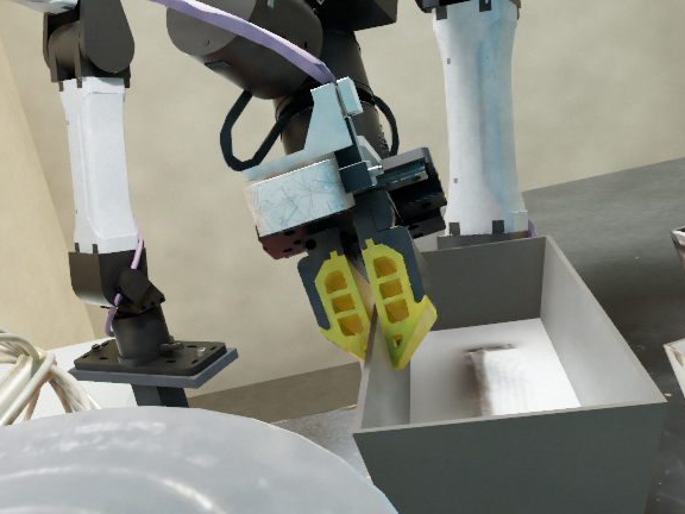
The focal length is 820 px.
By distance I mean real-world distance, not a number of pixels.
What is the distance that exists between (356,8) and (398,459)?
0.896 feet

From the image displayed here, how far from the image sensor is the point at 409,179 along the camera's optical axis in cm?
41.7

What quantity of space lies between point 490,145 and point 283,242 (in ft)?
1.000

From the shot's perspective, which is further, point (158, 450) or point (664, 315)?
point (664, 315)

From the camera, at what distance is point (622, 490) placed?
0.972 feet

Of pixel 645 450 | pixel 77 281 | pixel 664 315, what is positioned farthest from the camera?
pixel 77 281

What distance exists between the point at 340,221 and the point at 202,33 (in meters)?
0.115

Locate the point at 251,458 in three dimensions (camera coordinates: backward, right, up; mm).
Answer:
(-249, -28, -61)

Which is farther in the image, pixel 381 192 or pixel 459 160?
pixel 459 160

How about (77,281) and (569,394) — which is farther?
(77,281)

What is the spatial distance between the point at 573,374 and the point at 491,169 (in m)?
0.292

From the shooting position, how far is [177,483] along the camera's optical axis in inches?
9.63

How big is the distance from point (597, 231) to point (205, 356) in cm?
59.0

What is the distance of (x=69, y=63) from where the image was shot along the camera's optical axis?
90.5cm

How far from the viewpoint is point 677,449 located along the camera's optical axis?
632 millimetres

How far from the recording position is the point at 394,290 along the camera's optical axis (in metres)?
0.423

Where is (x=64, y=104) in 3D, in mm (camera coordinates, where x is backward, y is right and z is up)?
(-919, -312, 172)

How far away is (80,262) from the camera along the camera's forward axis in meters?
0.935

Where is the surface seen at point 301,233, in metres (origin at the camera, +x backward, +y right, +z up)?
(-0.424, -0.021, 0.012)

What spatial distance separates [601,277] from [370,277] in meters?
0.664

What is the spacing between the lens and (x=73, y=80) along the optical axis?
2.955 ft

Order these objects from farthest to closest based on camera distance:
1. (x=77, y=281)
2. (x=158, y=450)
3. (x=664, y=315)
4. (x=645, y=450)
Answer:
(x=77, y=281)
(x=664, y=315)
(x=645, y=450)
(x=158, y=450)

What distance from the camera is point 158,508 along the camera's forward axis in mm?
235
